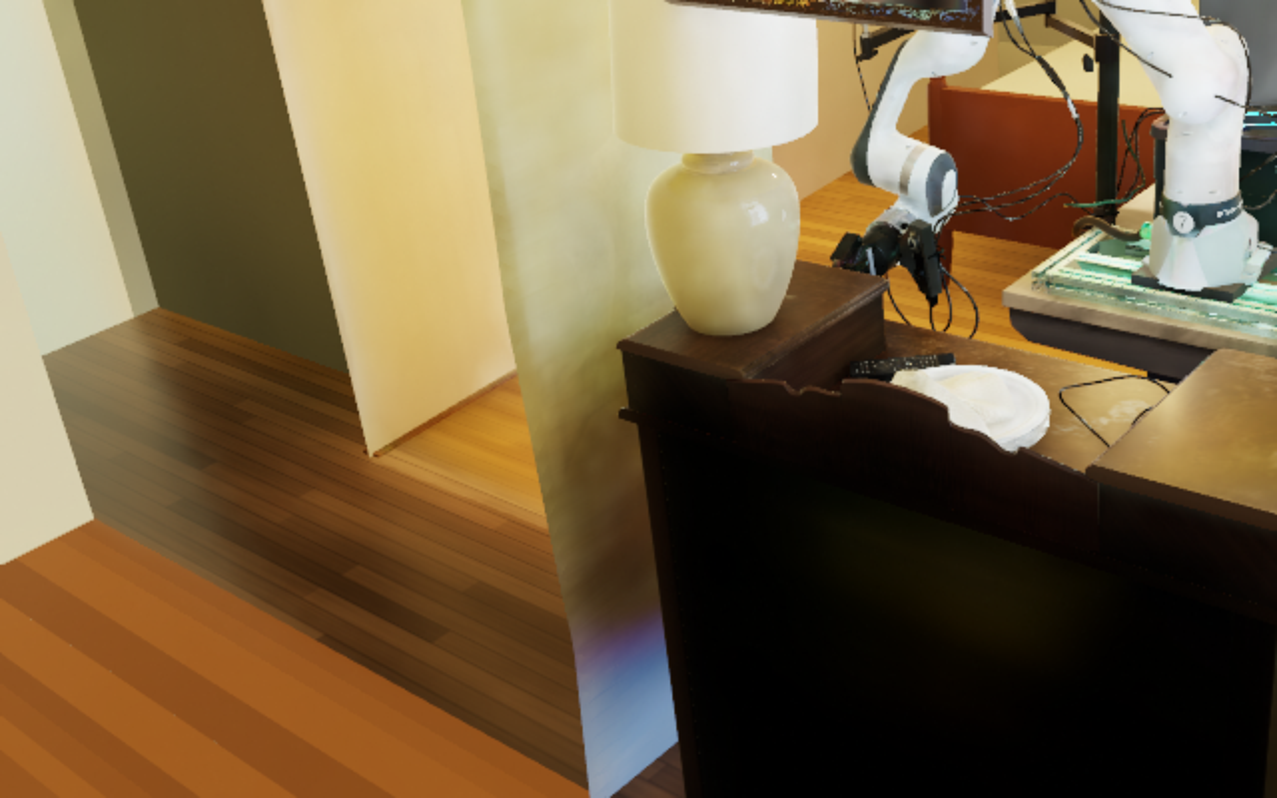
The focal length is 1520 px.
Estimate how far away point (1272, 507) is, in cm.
167.7
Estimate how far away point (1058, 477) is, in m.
1.834
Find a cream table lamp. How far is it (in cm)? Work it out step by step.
Position in the image: (733, 200)
Opposite edges: (648, 242), (797, 242)
Apparent span = 797 − 648 = 149 px
Actual span ≈ 21.5 cm
Distance = focal length × actual span / apparent span = 1520 × 21.5 / 149 = 219.3 cm
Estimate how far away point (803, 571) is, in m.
2.237
